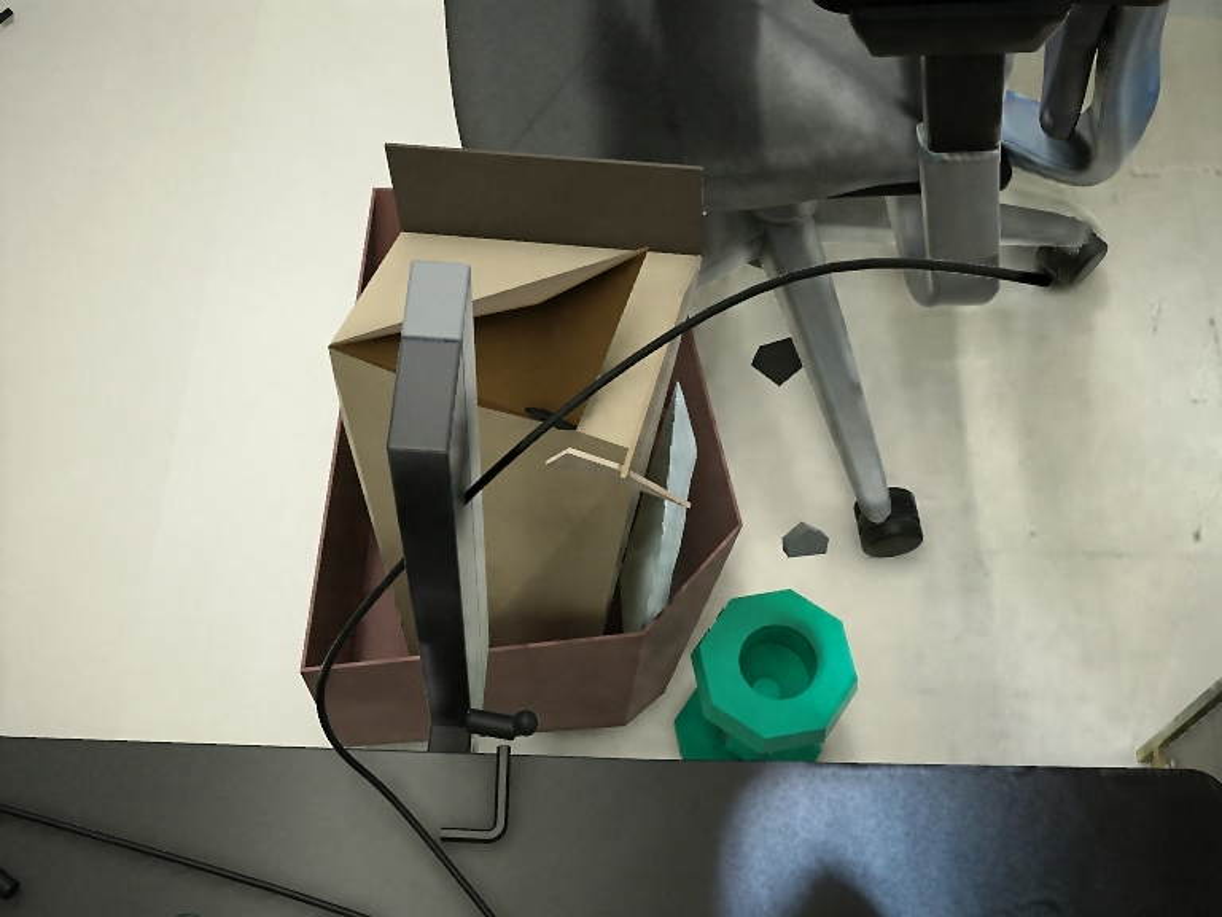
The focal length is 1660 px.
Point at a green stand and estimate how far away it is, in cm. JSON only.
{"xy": [747, 706], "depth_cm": 132.5}
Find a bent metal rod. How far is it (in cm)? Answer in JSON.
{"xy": [503, 760], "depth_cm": 78.3}
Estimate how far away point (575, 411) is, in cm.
102.1
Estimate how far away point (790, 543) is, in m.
0.730
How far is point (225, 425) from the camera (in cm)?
165.0
